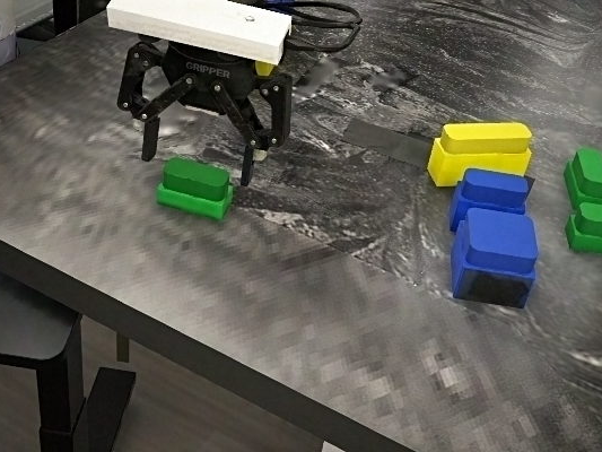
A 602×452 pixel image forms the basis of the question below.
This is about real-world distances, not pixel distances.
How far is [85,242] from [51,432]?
726 mm

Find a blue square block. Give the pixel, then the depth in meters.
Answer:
[488,276], 0.772 meters

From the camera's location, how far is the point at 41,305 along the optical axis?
95.4 centimetres

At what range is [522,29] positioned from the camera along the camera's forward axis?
122.0 centimetres

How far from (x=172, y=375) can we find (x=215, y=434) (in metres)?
0.18

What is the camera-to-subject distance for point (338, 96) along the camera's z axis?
40.49 inches

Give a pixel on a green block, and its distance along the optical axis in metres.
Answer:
(215,198), 0.822 metres

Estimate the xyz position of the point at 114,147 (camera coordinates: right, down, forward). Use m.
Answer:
(-0.183, -0.077, 0.901)

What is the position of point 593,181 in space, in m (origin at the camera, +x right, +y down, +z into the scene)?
(0.287, -0.044, 0.895)

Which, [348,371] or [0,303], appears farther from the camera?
[0,303]

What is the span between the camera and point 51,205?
82.2 centimetres

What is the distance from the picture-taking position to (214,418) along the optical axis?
1880mm

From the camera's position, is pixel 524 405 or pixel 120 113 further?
pixel 120 113

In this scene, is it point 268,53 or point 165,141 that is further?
point 165,141

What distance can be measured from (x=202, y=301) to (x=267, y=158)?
0.21 m

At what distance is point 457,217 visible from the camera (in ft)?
2.80

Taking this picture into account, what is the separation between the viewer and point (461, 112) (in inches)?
40.76

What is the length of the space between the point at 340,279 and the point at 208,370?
14.2cm

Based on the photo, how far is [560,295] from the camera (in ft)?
2.67
